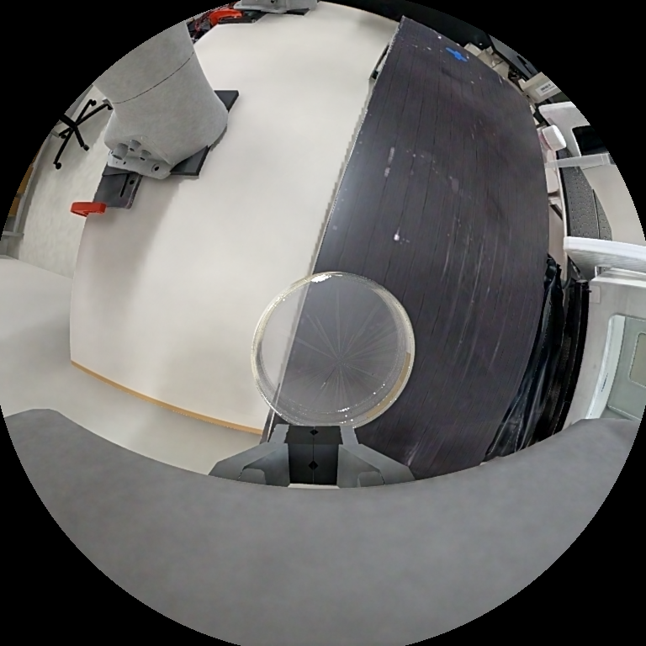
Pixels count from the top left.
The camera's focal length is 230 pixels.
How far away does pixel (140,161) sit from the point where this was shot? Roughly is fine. It's roughly 8 in from the lens.
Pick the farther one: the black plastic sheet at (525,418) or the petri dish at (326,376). The black plastic sheet is farther.
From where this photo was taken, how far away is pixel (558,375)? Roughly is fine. Looks like 8 in.
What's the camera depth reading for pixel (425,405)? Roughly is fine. The camera is 6 in from pixel (425,405).
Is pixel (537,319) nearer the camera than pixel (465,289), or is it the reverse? Pixel (465,289) is closer to the camera.
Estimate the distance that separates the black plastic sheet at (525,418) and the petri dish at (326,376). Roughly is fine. Roughly 11 in.
